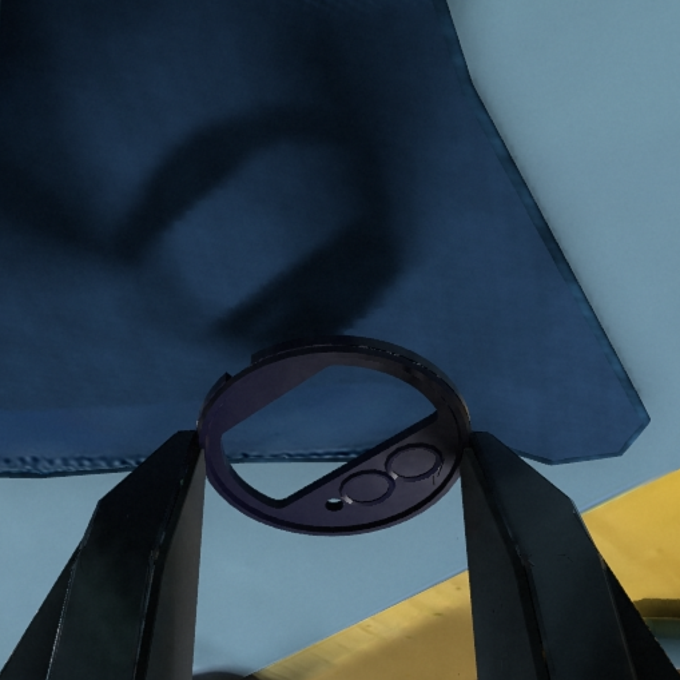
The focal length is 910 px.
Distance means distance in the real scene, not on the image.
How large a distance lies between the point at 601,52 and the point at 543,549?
0.060 metres

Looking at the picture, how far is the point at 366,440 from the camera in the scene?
0.485ft

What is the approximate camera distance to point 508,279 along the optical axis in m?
0.127

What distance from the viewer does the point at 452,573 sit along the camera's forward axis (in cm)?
17.9

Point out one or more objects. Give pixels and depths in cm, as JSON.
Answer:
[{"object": "dark purple ring", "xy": [362, 485], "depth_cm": 11.8}]

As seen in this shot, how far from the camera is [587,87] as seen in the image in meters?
0.114

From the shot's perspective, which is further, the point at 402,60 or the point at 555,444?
the point at 555,444

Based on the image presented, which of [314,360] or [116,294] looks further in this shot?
[116,294]

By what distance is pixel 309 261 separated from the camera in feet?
0.405

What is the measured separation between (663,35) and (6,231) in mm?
85

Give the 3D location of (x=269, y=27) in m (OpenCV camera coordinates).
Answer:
(-0.008, -0.035, 0.102)

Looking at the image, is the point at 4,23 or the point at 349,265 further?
the point at 349,265

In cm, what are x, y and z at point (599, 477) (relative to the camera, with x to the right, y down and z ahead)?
(4.6, 2.4, 16.1)

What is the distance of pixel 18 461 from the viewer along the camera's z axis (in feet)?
0.489

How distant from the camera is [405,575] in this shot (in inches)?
7.03

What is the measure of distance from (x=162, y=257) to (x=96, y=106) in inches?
0.88

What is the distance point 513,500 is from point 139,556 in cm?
3.9

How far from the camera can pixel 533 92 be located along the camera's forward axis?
0.114 metres
